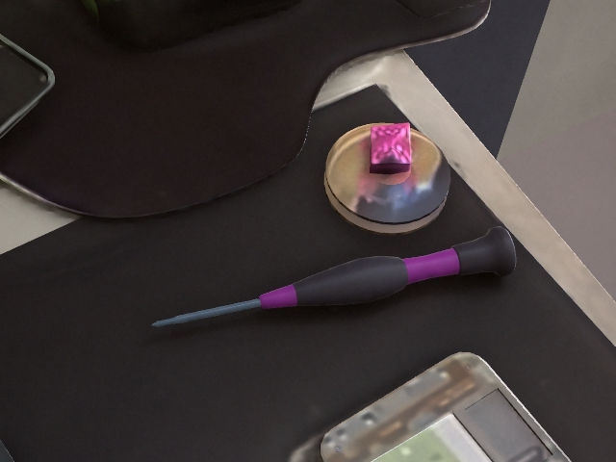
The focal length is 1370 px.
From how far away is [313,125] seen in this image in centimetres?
51.6

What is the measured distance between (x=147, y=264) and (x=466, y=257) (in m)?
0.110

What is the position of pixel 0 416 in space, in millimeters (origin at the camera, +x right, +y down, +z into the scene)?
(-98, 59, 434)

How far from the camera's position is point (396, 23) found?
548 millimetres

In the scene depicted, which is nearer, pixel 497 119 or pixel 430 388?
pixel 430 388

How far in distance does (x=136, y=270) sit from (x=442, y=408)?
11.5cm

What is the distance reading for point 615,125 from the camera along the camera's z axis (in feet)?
5.101

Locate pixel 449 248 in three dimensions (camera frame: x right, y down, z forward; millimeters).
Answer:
(51, 6, 489)

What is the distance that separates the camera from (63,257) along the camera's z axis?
471 mm

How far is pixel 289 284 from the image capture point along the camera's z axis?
474 millimetres

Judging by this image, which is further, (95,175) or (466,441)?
(95,175)

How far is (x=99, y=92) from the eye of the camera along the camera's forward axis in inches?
20.12

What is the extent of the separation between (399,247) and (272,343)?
0.202ft

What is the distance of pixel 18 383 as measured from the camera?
44.1cm

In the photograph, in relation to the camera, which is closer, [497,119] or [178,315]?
[178,315]

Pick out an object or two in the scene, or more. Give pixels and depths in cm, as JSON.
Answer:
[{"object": "opened grey phone", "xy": [408, 405], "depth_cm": 44.1}, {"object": "round beige disc", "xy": [378, 176], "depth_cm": 48.7}]

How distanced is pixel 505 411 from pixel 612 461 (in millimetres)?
39

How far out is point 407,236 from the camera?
1.609 feet
